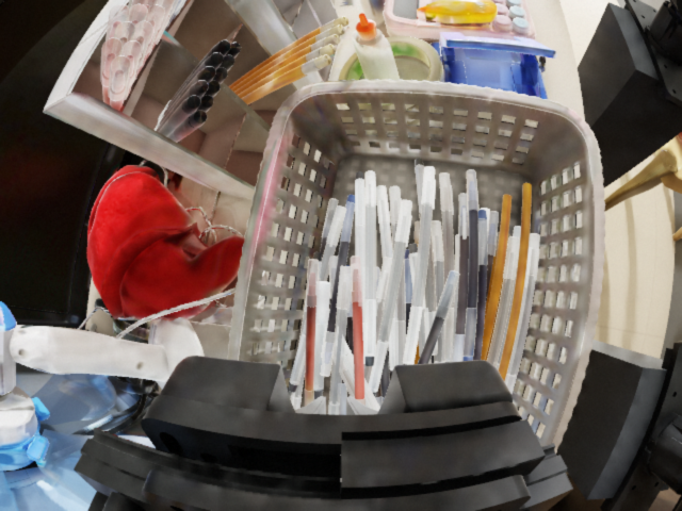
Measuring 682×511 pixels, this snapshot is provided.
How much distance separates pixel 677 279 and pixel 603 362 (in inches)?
39.05

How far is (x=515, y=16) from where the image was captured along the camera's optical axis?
193 millimetres

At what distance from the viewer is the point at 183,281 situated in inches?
9.06

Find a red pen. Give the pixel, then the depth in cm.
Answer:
(360,366), 19.4 cm

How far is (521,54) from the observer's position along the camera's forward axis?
18.7cm

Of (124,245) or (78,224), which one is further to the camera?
(78,224)

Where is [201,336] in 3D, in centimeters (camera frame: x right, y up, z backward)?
(-13.5, -7.9, -26.0)

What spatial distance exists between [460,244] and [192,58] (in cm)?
21.1

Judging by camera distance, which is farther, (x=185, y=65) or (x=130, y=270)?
(x=130, y=270)

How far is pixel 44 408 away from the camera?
13.8cm

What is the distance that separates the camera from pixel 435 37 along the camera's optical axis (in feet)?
0.776

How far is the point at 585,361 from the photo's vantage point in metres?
0.117

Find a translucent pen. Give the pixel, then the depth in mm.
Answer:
(426, 188), 205 mm

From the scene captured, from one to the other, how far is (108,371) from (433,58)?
0.355 meters

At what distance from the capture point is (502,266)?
189 millimetres

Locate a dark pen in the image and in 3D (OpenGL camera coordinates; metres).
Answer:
[473,279], at (0.089, -0.016, -0.187)

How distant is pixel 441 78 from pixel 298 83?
13.9 centimetres

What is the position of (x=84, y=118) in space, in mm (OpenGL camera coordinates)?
(-147, 79, -113)

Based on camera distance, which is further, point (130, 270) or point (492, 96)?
point (130, 270)

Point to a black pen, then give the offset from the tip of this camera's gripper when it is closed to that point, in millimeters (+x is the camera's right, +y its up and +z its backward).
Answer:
(196,117), offset (-58, 137, 42)

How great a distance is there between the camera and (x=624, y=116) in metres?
0.247

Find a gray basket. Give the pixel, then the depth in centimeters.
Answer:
(319, 110), 20.0 centimeters
